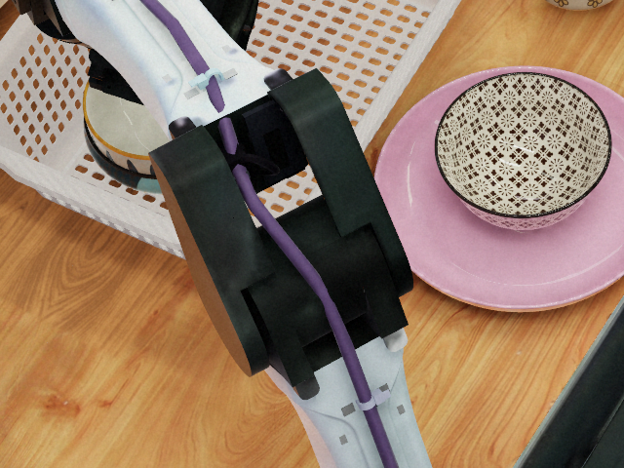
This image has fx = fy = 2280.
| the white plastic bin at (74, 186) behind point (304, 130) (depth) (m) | 0.4 |
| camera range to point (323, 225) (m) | 1.1 |
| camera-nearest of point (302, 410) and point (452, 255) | point (302, 410) |
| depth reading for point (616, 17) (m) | 1.6 |
